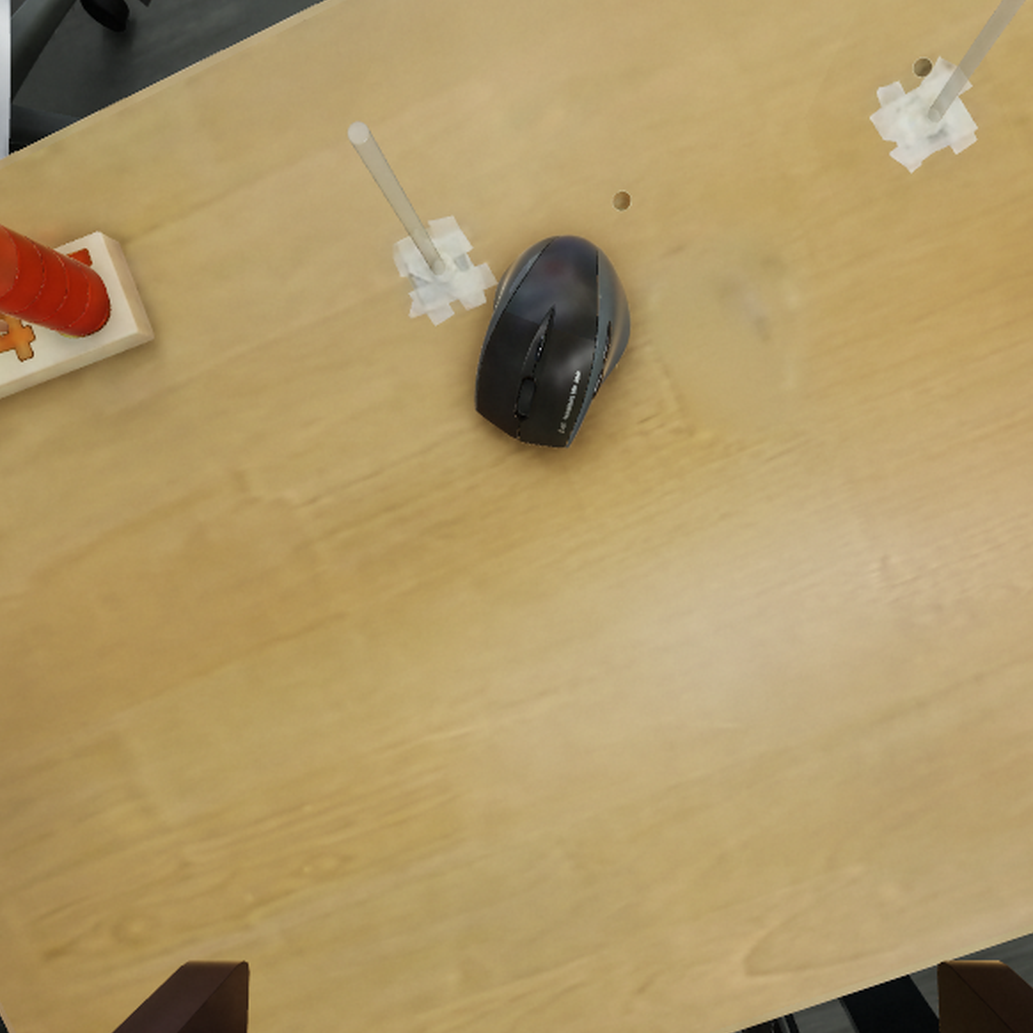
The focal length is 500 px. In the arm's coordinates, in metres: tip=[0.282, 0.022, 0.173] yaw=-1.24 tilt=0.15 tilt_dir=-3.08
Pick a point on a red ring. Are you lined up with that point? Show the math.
Red ring: at (31, 288)
Going straight down, the gripper lands at: (592, 630)
Offset right in the image ≈ -0.252 m
Offset up in the image ≈ 0.166 m
Image right, in the arm's axes = (cos(yaw), sin(yaw)) = (cos(-1.24), sin(-1.24)) = (0.325, -0.946)
Image up, in the arm's axes = (-sin(yaw), cos(yaw)) = (0.946, 0.325)
Move = offset right × image right + offset up × image up = -0.252 × (0.325, -0.946) + 0.166 × (0.946, 0.325) = (0.075, 0.292) m
Goal = tip + move = (0.282, 0.022) + (0.075, 0.292) = (0.357, 0.314) m
Distance to move = √(0.075² + 0.292²) = 0.301 m
Lined up (within 0.02 m)? 0.301 ≥ 0.02, so no
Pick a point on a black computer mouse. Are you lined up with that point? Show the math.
Black computer mouse: at (533, 366)
Going straight down, the gripper lands at: (592, 630)
Offset right in the image ≈ -0.028 m
Offset up in the image ≈ 0.132 m
Image right, in the arm's axes = (cos(yaw), sin(yaw)) = (cos(-1.24), sin(-1.24)) = (0.325, -0.946)
Image up, in the arm's axes = (-sin(yaw), cos(yaw)) = (0.946, 0.325)
Move = offset right × image right + offset up × image up = -0.028 × (0.325, -0.946) + 0.132 × (0.946, 0.325) = (0.116, 0.069) m
Goal = tip + move = (0.282, 0.022) + (0.116, 0.069) = (0.398, 0.091) m
Distance to move = √(0.116² + 0.069²) = 0.135 m
Lined up (within 0.02 m)? 0.135 ≥ 0.02, so no
